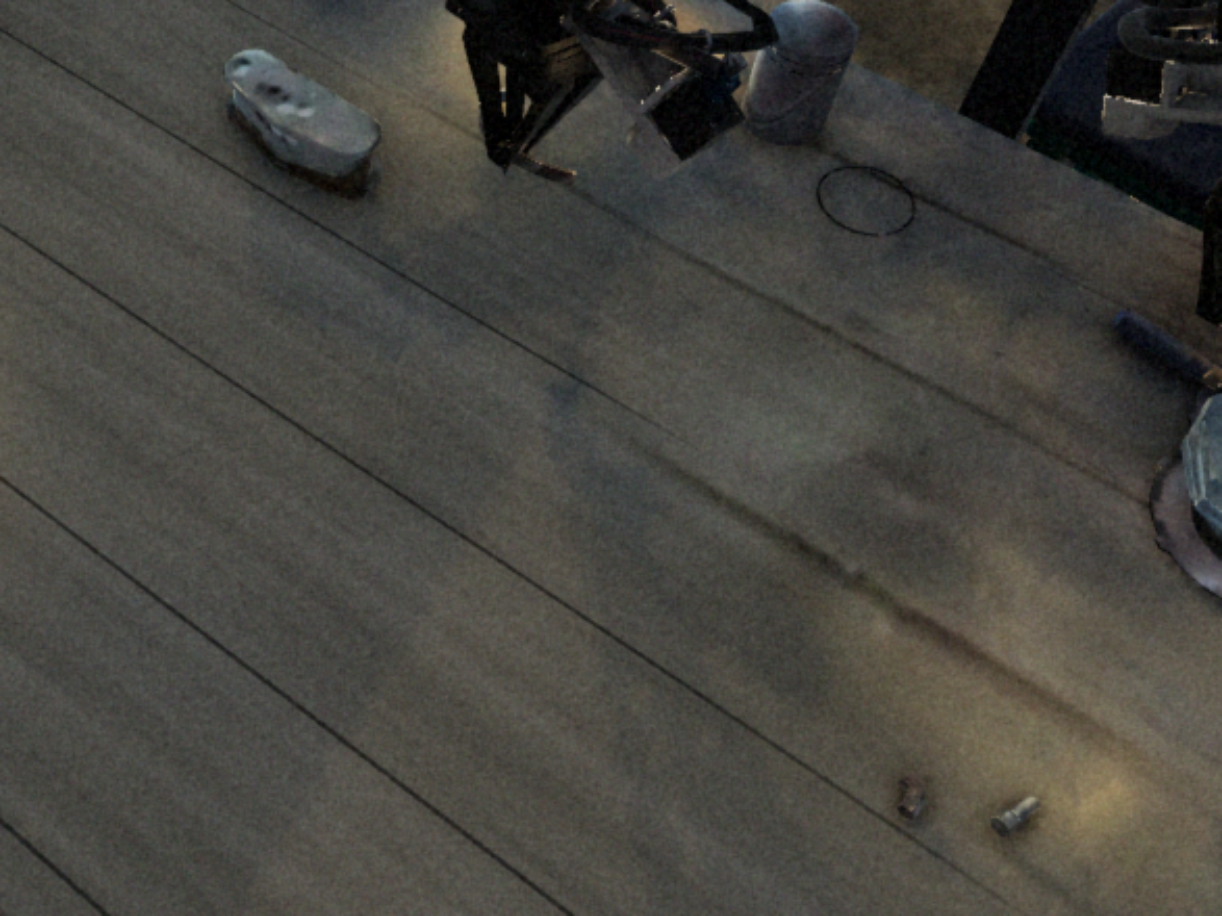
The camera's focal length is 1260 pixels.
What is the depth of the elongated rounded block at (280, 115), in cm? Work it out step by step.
Real span ≈ 11.1 cm
Endpoints: (225, 81), (382, 178)
Span in pixels = √((382 − 225)² + (178 − 81)²) = 185 px
Distance = focal length × real span ÷ span in pixels = 1260 × 11.1 ÷ 185 = 75.6 cm
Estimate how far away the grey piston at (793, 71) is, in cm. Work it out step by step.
Real span ≈ 5.4 cm
Endpoints: (756, 59), (841, 87)
Span in pixels = √((841 − 756)² + (87 − 59)²) = 89 px
Distance = focal length × real span ÷ span in pixels = 1260 × 5.4 ÷ 89 = 76.4 cm
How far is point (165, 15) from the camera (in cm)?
84.0
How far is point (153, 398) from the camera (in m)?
0.668
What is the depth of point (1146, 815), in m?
0.562
